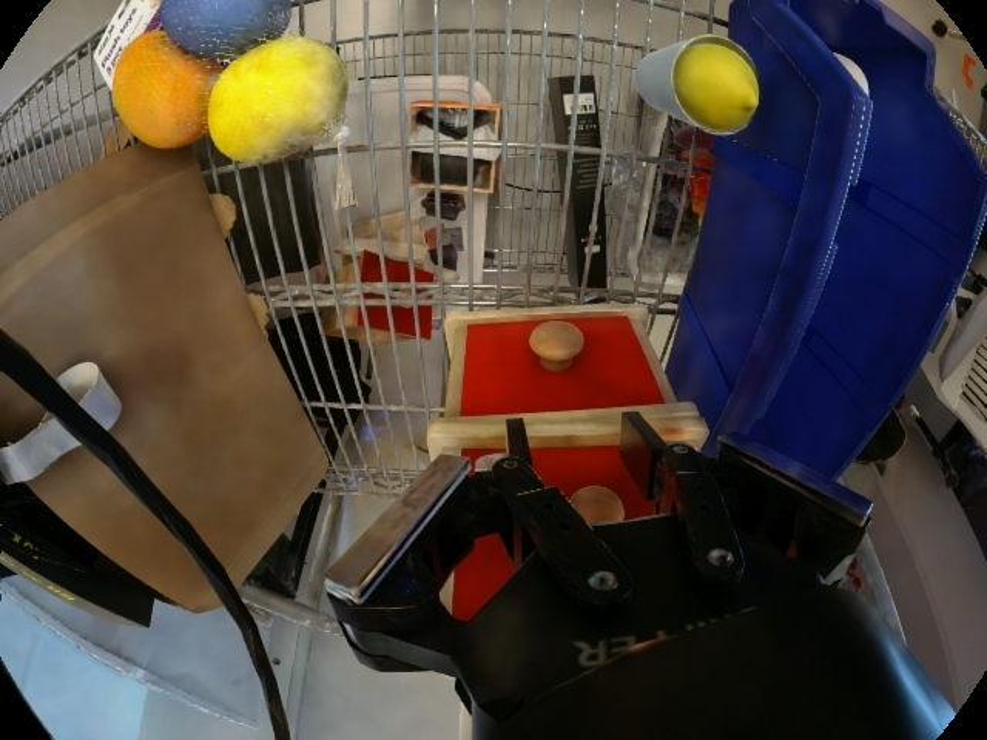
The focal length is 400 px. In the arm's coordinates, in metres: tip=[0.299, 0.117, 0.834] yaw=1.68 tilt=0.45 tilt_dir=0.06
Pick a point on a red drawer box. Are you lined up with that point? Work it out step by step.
Red drawer box: pixel (552, 356)
Where the gripper would land: (508, 138)
Gap right in the picture ≈ 0.000 m
Gap up in the picture ≈ -0.009 m
Picture right, in the arm's axes = (cos(yaw), sin(yaw)) = (cos(1.68), sin(1.68)) = (-0.109, 0.994)
Picture up, in the arm's axes = (-sin(yaw), cos(yaw)) = (-0.994, -0.109)
Move = gap right × picture right + gap up × picture up = 0.000 × (-0.109, 0.994) + (-0.009) × (-0.994, -0.109) = (0.009, 0.001) m
Target = tip + move = (0.299, 0.117) + (0.009, 0.001) = (0.308, 0.118) m
Distance to move = √(0.009² + 0.001²) = 0.009 m
Lined up (within 0.02 m)? 0.009 < 0.02, so yes
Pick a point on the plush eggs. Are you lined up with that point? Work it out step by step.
Plush eggs: pixel (296, 94)
Where the gripper would land: (508, 138)
Gap right in the picture ≈ -0.121 m
Gap up in the picture ≈ 0.141 m
Picture right, in the arm's axes = (cos(yaw), sin(yaw)) = (cos(1.68), sin(1.68)) = (-0.109, 0.994)
Picture up, in the arm's axes = (-sin(yaw), cos(yaw)) = (-0.994, -0.109)
Move = gap right × picture right + gap up × picture up = -0.121 × (-0.109, 0.994) + 0.141 × (-0.994, -0.109) = (-0.127, -0.136) m
Target = tip + move = (0.299, 0.117) + (-0.127, -0.136) = (0.172, -0.019) m
Distance to move = √((-0.127)² + (-0.136)²) = 0.186 m
Lined up (within 0.02 m)? 0.186 ≥ 0.02, so no
